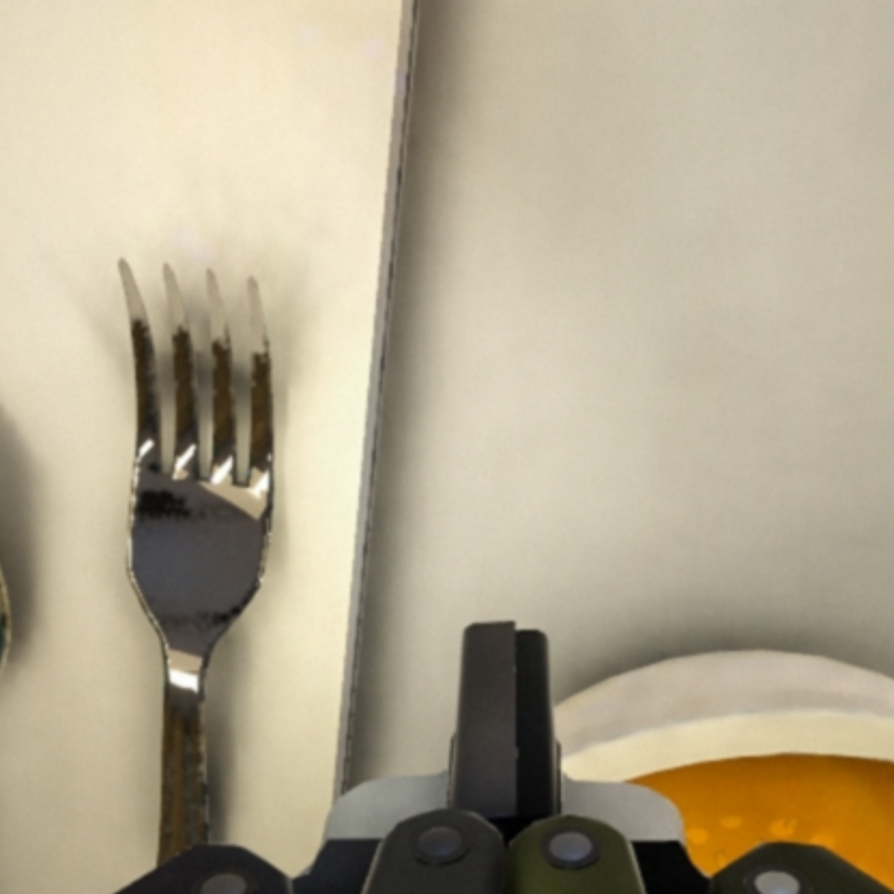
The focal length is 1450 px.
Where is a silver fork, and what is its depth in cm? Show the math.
Pixel: (207, 527)
Edge pixels: (127, 562), (266, 558)
Span in the image = sqrt((266 - 127)^2 + (562 - 558)^2) = 139 px
Actual span: about 2.2 cm
Depth = focal length * actual span / span in the image = 1450 * 2.2 / 139 = 22.9 cm
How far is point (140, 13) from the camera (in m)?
0.204
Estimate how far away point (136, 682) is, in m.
0.256
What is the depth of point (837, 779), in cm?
24.2
